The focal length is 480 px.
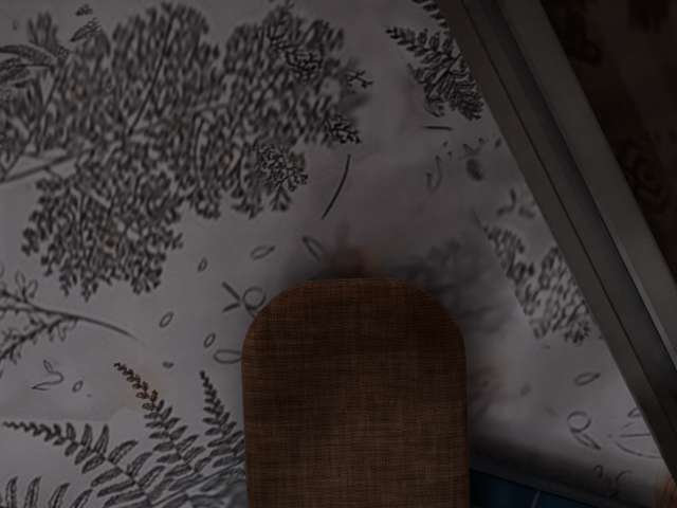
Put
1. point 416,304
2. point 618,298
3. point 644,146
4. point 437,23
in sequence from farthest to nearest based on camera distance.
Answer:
1. point 618,298
2. point 644,146
3. point 437,23
4. point 416,304

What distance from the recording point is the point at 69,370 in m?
0.160

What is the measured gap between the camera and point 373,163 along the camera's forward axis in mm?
152

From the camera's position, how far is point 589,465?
0.520ft

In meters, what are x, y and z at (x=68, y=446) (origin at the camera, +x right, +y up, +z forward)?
(-0.090, -0.064, 0.162)

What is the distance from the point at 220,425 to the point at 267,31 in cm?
12.7

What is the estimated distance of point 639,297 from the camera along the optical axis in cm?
19.7

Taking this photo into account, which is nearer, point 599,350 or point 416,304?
point 416,304

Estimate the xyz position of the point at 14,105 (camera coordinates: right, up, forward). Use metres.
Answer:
(-0.103, 0.047, 0.153)

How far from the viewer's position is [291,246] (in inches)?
6.10

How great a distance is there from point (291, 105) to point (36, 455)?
0.471 feet

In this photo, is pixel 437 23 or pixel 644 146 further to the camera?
pixel 644 146

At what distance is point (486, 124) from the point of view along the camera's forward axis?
0.151 metres

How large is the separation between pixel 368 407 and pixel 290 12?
0.390 feet

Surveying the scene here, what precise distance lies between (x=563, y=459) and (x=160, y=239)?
149 millimetres

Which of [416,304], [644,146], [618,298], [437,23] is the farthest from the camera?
[618,298]

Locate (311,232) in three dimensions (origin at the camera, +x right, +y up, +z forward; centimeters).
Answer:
(-0.9, 0.7, 15.4)

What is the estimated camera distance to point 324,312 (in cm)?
12.3

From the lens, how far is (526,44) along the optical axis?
182 mm

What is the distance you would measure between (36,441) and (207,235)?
0.091 meters

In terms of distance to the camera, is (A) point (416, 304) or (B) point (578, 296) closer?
(A) point (416, 304)

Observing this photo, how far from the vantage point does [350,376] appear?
12.4 centimetres
